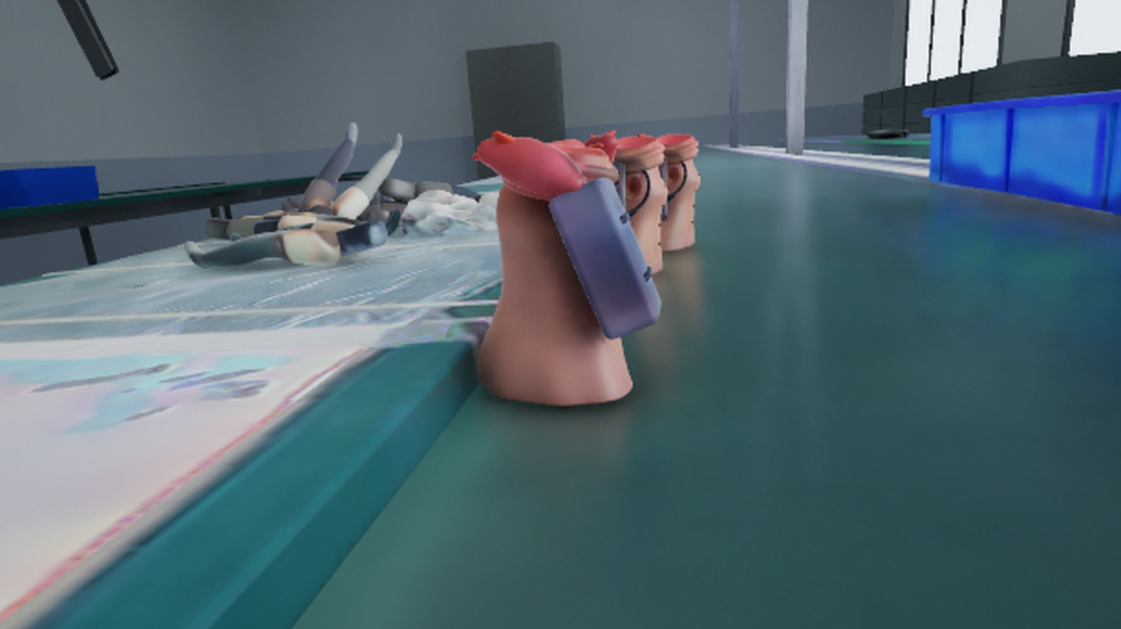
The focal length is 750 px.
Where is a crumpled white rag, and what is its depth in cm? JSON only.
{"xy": [421, 213], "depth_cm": 60.0}
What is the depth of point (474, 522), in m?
0.163
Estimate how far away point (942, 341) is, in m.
0.267
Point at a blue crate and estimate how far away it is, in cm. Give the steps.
Pixel: (1081, 141)
Opposite edges: (1083, 93), (1093, 210)
Span in pixels = sqrt((1093 - 1083)^2 + (210 - 93)^2) = 117 px
Actual span: about 7.6 cm
Depth = focal length * actual span / span in pixels = 750 * 7.6 / 117 = 48.7 cm
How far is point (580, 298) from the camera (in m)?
0.230
